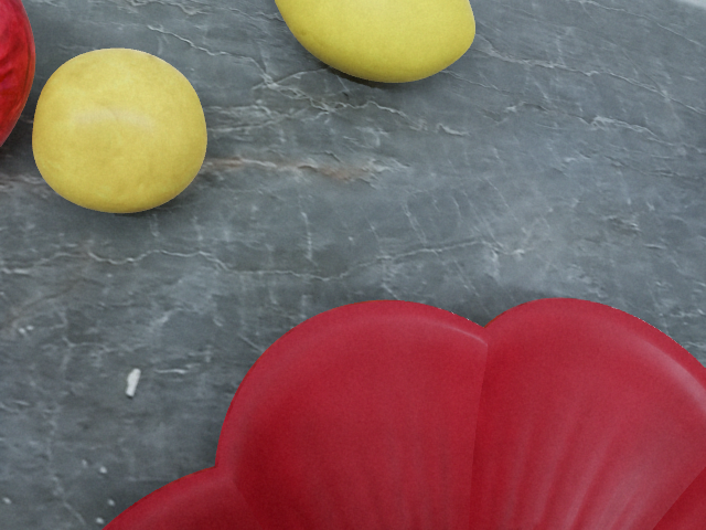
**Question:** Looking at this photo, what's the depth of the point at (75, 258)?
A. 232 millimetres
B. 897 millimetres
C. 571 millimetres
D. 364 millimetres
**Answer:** A

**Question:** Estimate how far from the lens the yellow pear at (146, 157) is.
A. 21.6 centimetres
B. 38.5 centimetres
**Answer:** A

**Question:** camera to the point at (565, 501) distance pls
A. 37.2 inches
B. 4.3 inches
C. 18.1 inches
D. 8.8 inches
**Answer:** D

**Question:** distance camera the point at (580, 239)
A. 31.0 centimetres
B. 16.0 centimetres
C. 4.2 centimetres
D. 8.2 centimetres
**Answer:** A

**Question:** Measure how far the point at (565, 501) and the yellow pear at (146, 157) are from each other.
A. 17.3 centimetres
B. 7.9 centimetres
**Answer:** A

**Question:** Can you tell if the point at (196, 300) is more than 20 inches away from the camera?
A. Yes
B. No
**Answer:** B

